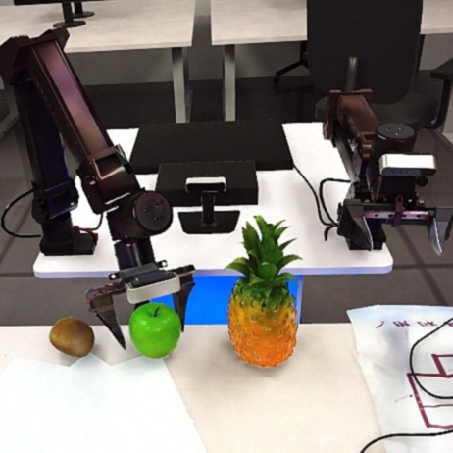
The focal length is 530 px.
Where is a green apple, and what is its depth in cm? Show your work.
Location: (144, 327)
Edge pixels: (154, 302), (154, 358)
Span in pixels = 358 − 302 = 56 px
Actual span ≈ 8.4 cm
Distance from the camera = focal length × actual span / span in pixels = 530 × 8.4 / 56 = 79.5 cm
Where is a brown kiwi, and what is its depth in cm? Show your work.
Location: (65, 338)
Edge pixels: (52, 327), (93, 345)
Span in pixels = √((93 − 52)² + (345 − 327)²) = 45 px
Actual span ≈ 7.0 cm
Distance from the camera = focal length × actual span / span in pixels = 530 × 7.0 / 45 = 82.4 cm
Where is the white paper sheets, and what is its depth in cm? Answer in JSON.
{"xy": [89, 388], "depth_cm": 76.2}
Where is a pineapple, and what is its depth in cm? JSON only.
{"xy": [271, 304], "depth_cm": 72.3}
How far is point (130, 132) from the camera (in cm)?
160.3
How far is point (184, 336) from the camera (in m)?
0.843
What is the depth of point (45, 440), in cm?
69.2
